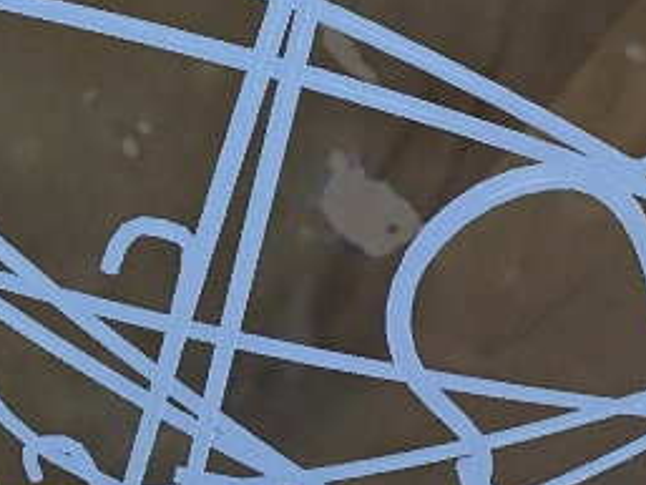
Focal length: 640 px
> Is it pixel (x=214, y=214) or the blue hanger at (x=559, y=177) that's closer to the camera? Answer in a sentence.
Of pixel (x=214, y=214) and the blue hanger at (x=559, y=177), the one in front from the camera's view is the blue hanger at (x=559, y=177).
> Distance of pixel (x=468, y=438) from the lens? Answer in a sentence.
Measured from the camera, pixel (x=468, y=438) is 136 millimetres away.
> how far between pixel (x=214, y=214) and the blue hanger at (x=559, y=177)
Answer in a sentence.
The segment joining pixel (x=214, y=214) and the blue hanger at (x=559, y=177) has a length of 68 millimetres.
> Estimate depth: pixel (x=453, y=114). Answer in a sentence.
From the lens, pixel (x=453, y=114) is about 133 millimetres away.
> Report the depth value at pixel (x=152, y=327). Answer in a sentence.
Pixel (x=152, y=327) appears at a camera distance of 162 millimetres.
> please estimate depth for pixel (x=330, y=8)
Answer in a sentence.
The picture puts pixel (x=330, y=8) at a depth of 126 millimetres.
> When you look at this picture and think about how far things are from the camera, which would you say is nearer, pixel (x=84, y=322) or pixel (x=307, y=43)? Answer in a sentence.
Between pixel (x=84, y=322) and pixel (x=307, y=43), the one that comes first in depth is pixel (x=307, y=43).
